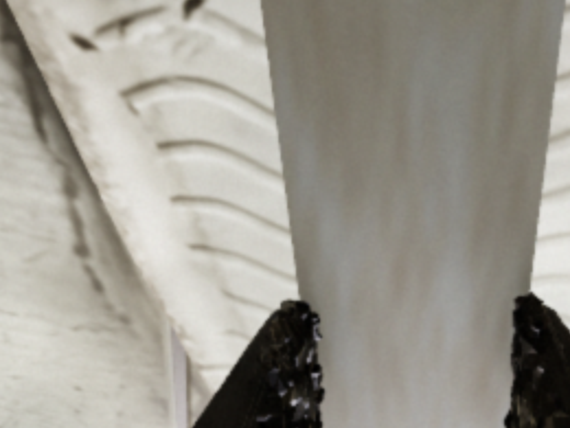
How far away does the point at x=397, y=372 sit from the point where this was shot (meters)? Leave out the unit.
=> 0.109
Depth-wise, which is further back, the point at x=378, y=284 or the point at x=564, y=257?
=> point at x=564, y=257
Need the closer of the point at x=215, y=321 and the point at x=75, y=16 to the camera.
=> point at x=75, y=16
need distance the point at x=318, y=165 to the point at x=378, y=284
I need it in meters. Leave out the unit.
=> 0.019
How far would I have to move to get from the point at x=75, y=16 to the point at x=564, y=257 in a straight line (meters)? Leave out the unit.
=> 0.133
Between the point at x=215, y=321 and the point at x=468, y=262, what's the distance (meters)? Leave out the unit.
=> 0.169
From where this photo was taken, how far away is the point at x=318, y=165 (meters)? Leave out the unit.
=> 0.087
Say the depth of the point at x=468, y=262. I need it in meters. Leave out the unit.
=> 0.094
